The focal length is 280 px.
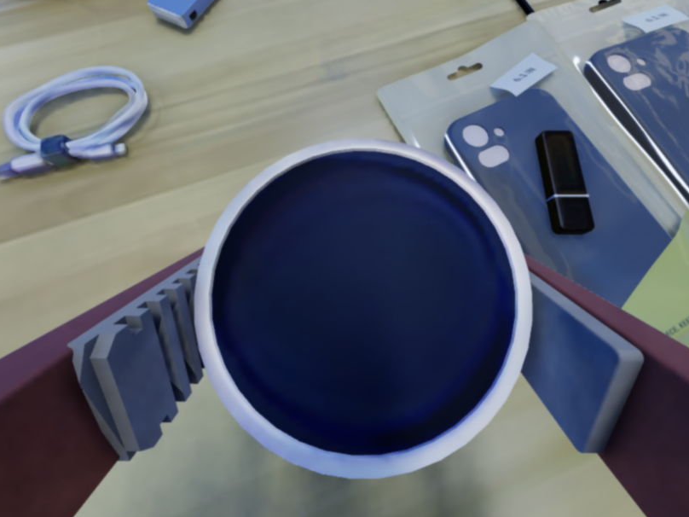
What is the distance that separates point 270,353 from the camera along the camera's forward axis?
0.161ft

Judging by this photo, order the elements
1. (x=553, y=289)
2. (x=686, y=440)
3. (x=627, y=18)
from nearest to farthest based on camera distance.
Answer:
(x=686, y=440) → (x=553, y=289) → (x=627, y=18)

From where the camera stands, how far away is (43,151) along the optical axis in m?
0.17

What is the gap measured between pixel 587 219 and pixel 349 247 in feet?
0.47

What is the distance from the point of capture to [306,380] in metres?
0.05

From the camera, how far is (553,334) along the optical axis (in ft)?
0.14

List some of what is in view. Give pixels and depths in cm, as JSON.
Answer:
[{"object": "blue cylinder", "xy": [419, 340], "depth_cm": 4.8}, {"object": "white coiled cable", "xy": [55, 151], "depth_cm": 16.4}, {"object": "dark phone case packet", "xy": [664, 69], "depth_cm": 15.7}, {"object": "black usb stick", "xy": [570, 180], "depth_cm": 13.5}]

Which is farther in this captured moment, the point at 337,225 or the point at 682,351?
the point at 337,225

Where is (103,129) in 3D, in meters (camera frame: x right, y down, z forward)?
(-0.136, -0.075, 0.171)

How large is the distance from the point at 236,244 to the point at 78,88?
21.3 centimetres

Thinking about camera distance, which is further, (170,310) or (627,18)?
(627,18)

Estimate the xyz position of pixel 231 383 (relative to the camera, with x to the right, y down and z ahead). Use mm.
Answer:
(-18, 20, 48)

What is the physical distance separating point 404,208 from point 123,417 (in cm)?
5.3

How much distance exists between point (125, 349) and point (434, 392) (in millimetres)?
45

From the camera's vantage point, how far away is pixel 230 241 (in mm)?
55

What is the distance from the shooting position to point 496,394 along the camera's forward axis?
4.5 cm

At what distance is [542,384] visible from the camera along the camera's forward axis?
47 mm

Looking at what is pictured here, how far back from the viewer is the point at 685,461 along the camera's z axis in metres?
0.03
